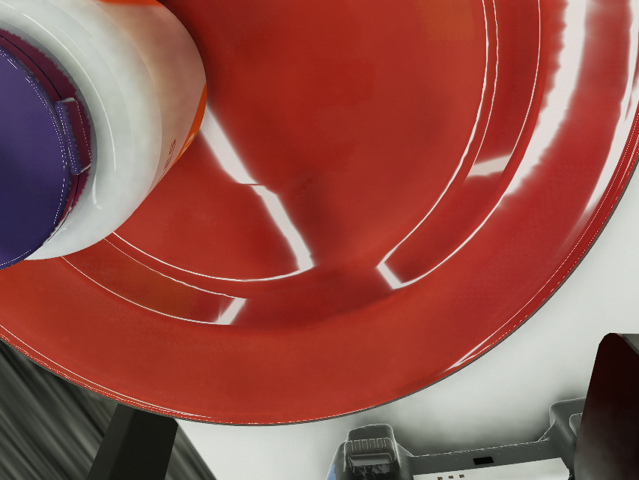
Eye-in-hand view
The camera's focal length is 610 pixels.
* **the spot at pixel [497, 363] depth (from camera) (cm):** 25.5
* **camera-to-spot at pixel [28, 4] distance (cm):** 11.5
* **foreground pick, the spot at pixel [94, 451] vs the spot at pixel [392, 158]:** spot at pixel [392, 158]
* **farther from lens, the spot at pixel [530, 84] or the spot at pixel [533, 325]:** spot at pixel [533, 325]
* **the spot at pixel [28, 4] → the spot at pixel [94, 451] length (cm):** 118.2
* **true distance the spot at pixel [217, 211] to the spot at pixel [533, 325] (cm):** 13.5
